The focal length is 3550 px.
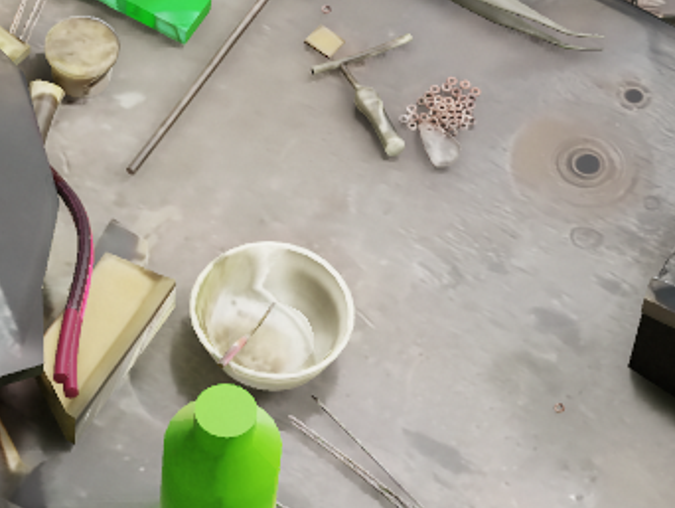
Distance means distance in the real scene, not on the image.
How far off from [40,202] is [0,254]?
3.1 cm

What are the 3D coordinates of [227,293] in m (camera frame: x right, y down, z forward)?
(-0.046, 0.017, 1.486)

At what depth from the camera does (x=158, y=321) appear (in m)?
1.478

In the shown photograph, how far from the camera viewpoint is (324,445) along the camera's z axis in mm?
1455

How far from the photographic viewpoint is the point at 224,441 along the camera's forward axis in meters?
1.347

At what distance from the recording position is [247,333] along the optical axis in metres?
1.483

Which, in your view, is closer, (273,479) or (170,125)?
(273,479)

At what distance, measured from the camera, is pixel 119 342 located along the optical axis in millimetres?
1453

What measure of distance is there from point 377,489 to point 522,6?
25.7 cm

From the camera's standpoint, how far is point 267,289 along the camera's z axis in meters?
1.493

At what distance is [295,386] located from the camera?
146.6cm

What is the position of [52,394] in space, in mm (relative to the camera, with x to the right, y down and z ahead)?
(-116, 57, 1446)

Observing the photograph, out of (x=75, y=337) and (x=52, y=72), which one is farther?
(x=52, y=72)

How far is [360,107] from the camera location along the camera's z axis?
155.3 cm

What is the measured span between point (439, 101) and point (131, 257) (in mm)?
161

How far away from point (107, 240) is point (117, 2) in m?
0.125

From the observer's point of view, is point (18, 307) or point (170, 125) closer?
point (18, 307)

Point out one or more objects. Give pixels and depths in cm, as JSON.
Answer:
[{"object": "bowl", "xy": [318, 331], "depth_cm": 148.4}]
